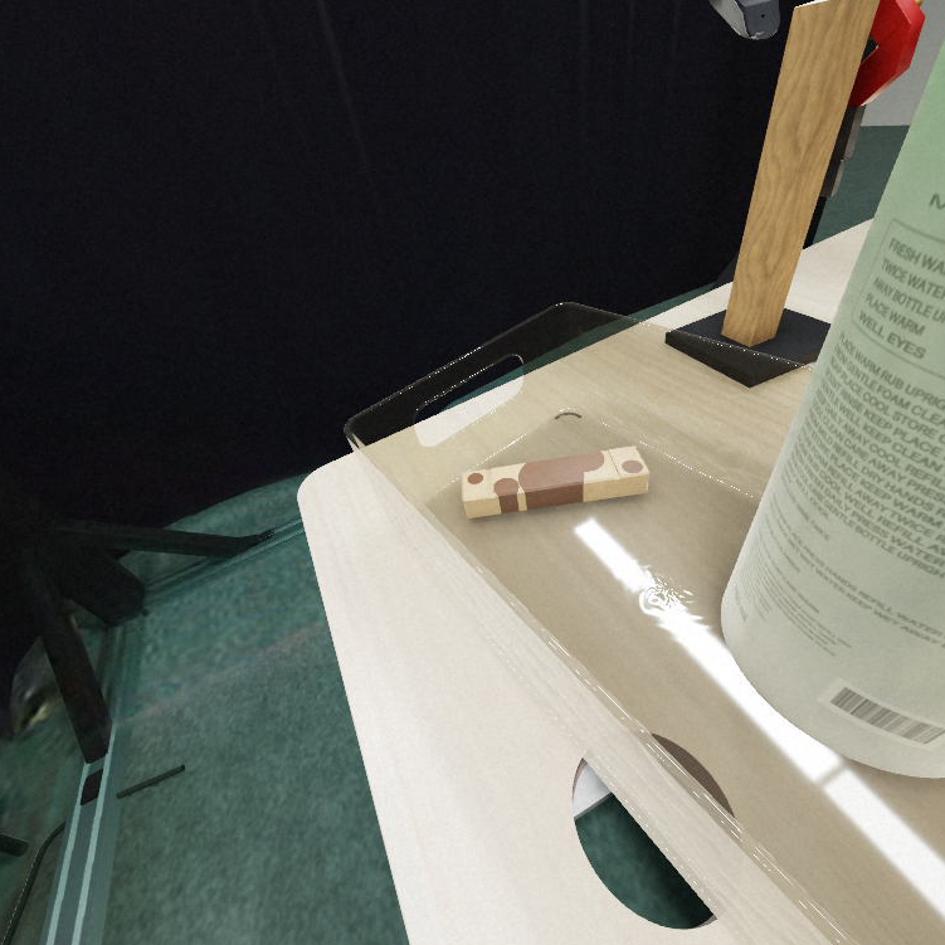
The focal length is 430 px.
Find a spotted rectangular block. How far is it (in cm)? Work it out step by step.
Location: (564, 477)
Edge pixels: (461, 496), (647, 468)
Span in the image = sqrt((647 - 461)**2 + (496 - 468)**2) = 188 px
Physical span ~ 9.6 cm
Depth = focal length * physical span / span in the image = 430 * 9.6 / 188 = 22.0 cm
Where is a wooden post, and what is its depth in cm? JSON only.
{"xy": [766, 329], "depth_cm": 28.6}
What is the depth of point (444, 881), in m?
0.139
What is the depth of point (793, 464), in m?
0.112
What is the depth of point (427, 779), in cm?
16.0
